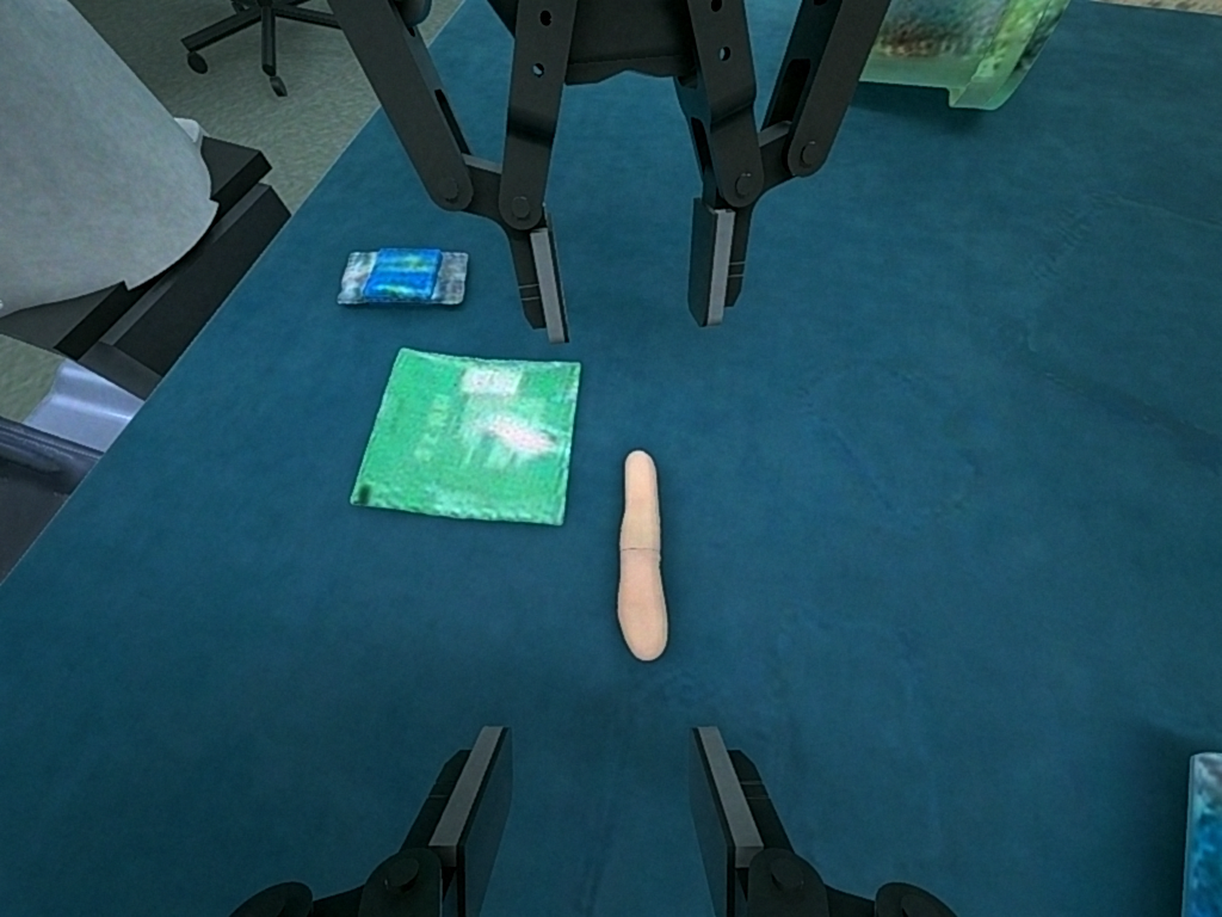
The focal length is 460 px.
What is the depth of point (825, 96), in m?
0.120
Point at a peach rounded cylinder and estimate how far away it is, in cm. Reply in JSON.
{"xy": [642, 468], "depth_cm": 20.5}
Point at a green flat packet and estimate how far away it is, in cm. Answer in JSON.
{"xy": [464, 443], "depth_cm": 21.9}
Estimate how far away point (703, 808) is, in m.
0.103
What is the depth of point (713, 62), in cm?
10.9
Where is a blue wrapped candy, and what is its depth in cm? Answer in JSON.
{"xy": [433, 282], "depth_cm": 25.8}
